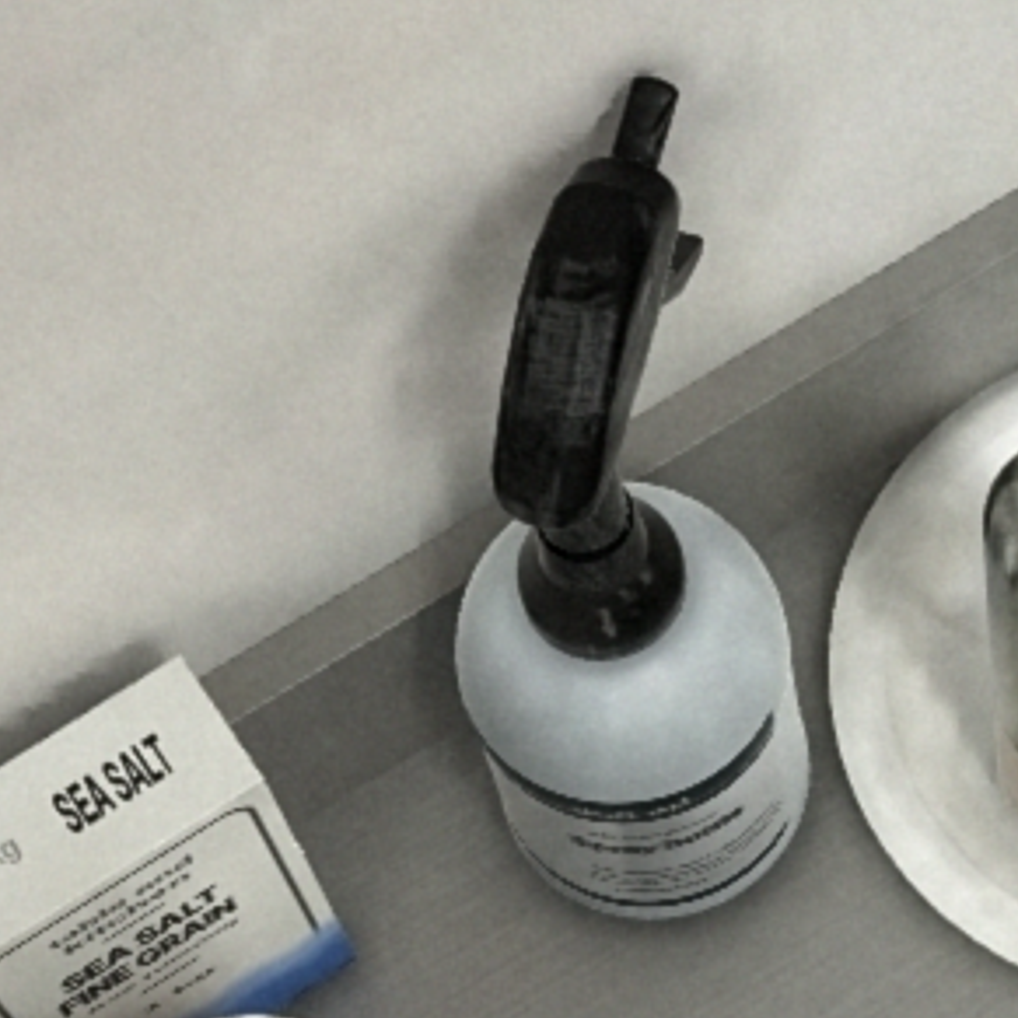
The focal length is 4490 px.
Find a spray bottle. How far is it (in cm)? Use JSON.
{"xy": [694, 673], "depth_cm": 125.6}
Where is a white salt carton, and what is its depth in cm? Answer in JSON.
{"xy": [99, 907], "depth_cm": 123.6}
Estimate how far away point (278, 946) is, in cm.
134.0
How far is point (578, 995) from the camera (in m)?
1.384
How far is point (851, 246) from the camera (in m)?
1.326
